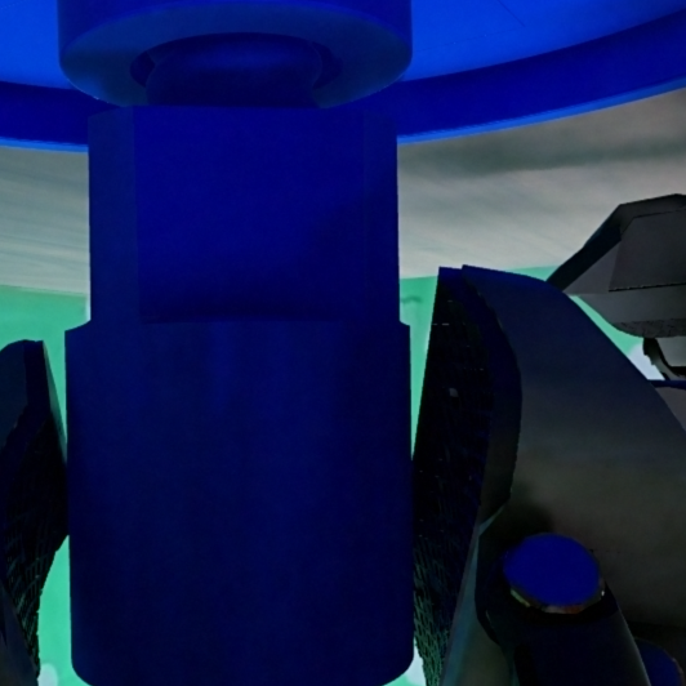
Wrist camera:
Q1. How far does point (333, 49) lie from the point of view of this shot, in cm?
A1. Roughly 11.6 cm from the viewpoint.

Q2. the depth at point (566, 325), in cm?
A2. It's about 9.3 cm away.

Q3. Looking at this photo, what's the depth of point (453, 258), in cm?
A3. Maybe 57.1 cm.

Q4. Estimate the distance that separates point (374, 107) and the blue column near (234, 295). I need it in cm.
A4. I'd say 12.1 cm.

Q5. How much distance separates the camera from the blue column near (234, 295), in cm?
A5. Its depth is about 10.3 cm.

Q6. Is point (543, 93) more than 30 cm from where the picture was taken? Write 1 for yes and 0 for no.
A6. 0

